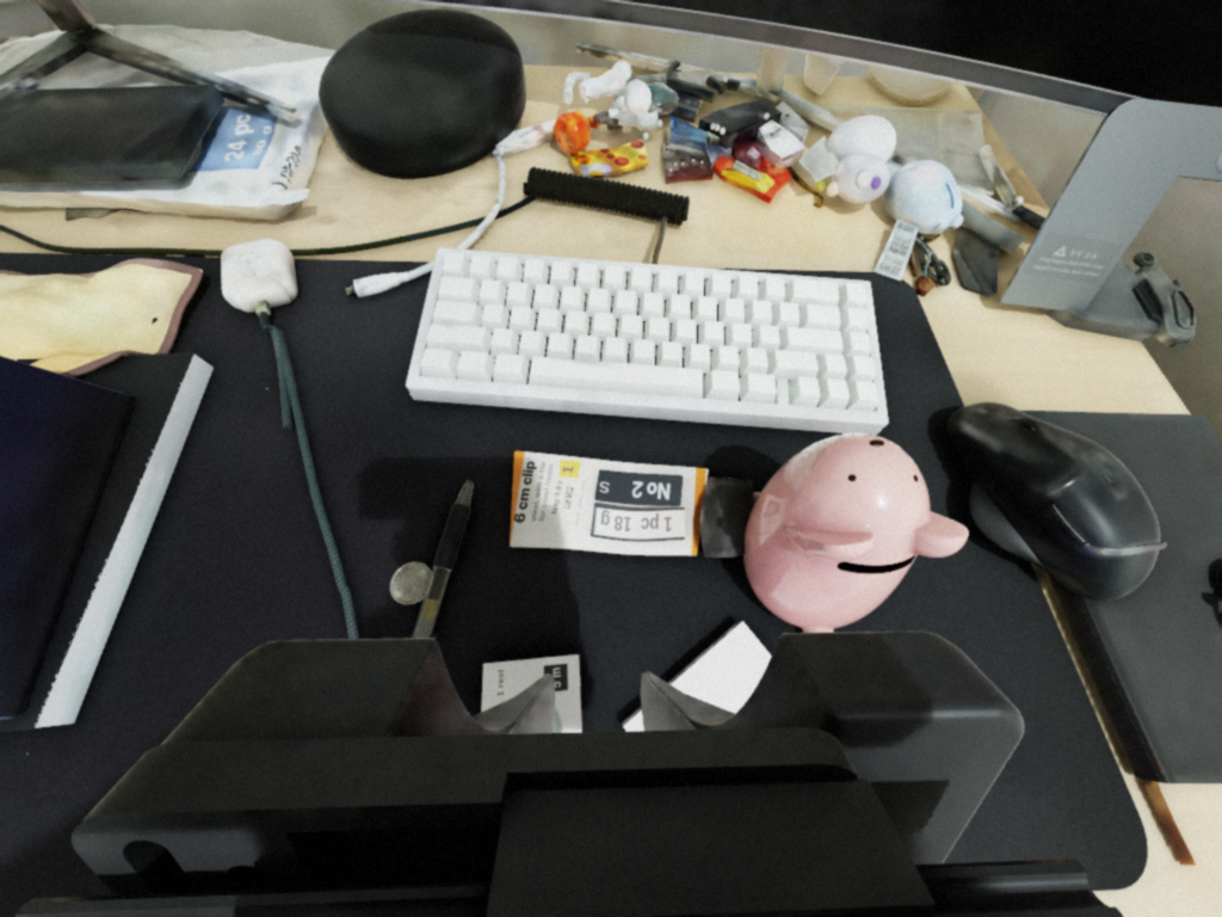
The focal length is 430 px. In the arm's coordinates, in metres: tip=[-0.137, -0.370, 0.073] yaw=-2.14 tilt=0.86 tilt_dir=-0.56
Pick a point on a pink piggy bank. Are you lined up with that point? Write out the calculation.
Pink piggy bank: pixel (841, 540)
Where the gripper would land, going straight down: (596, 675)
Offset right in the image ≈ 0.097 m
Offset up in the image ≈ 0.049 m
Image right, in the arm's axes = (cos(yaw), sin(yaw)) = (cos(-2.14), sin(-2.14)) = (-0.539, -0.842)
Image up, in the arm's axes = (-sin(yaw), cos(yaw)) = (0.842, -0.539)
Move = offset right · image right + offset up · image up = 0.097 · (-0.539, -0.842) + 0.049 · (0.842, -0.539) = (-0.011, -0.108) m
New position = tip + move = (-0.137, -0.370) + (-0.011, -0.108) = (-0.148, -0.478) m
Distance to move = √((-0.011)² + (-0.108)²) = 0.109 m
Lined up (within 0.02 m)? 0.109 ≥ 0.02, so no
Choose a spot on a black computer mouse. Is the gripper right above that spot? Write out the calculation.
Black computer mouse: pixel (1088, 540)
Where the gripper would land, going straight down: (596, 675)
Offset right in the image ≈ 0.262 m
Offset up in the image ≈ 0.062 m
Image right, in the arm's axes = (cos(yaw), sin(yaw)) = (cos(-2.14), sin(-2.14)) = (-0.539, -0.842)
Image up, in the arm's axes = (-sin(yaw), cos(yaw)) = (0.842, -0.539)
Move = offset right · image right + offset up · image up = 0.262 · (-0.539, -0.842) + 0.062 · (0.842, -0.539) = (-0.089, -0.254) m
New position = tip + move = (-0.137, -0.370) + (-0.089, -0.254) = (-0.226, -0.624) m
Distance to move = √((-0.089)² + (-0.254)²) = 0.269 m
Lined up (within 0.02 m)? 0.269 ≥ 0.02, so no
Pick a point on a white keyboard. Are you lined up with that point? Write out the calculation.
White keyboard: pixel (574, 333)
Where the gripper would land, going straight down: (596, 675)
Offset right in the image ≈ -0.017 m
Offset up in the image ≈ 0.211 m
Image right, in the arm's axes = (cos(yaw), sin(yaw)) = (cos(-2.14), sin(-2.14)) = (-0.539, -0.842)
Image up, in the arm's axes = (-sin(yaw), cos(yaw)) = (0.842, -0.539)
Move = offset right · image right + offset up · image up = -0.017 · (-0.539, -0.842) + 0.211 · (0.842, -0.539) = (0.187, -0.099) m
New position = tip + move = (-0.137, -0.370) + (0.187, -0.099) = (0.050, -0.469) m
Distance to move = √(0.187² + (-0.099)²) = 0.212 m
Lined up (within 0.02 m)? 0.212 ≥ 0.02, so no
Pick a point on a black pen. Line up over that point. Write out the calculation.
Black pen: pixel (456, 522)
Where the gripper would land, going straight down: (596, 675)
Offset right in the image ≈ -0.083 m
Offset up in the image ≈ 0.082 m
Image right, in the arm's axes = (cos(yaw), sin(yaw)) = (cos(-2.14), sin(-2.14)) = (-0.539, -0.842)
Image up, in the arm's axes = (-sin(yaw), cos(yaw)) = (0.842, -0.539)
Move = offset right · image right + offset up · image up = -0.083 · (-0.539, -0.842) + 0.082 · (0.842, -0.539) = (0.114, 0.026) m
New position = tip + move = (-0.137, -0.370) + (0.114, 0.026) = (-0.023, -0.344) m
Distance to move = √(0.114² + 0.026²) = 0.117 m
Lined up before the move (within 0.02 m)? 0.117 ≥ 0.02, so no
